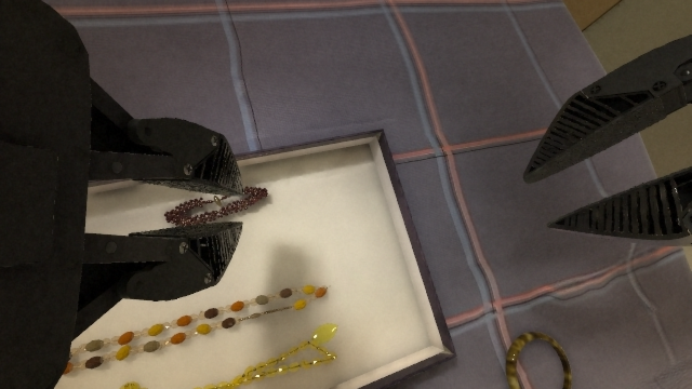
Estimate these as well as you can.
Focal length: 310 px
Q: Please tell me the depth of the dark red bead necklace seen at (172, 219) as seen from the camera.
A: 9.2 inches
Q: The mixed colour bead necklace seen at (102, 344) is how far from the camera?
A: 7.9 inches
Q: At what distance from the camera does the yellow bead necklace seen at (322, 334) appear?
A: 9.2 inches
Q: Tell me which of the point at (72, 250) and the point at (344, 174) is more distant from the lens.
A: the point at (344, 174)
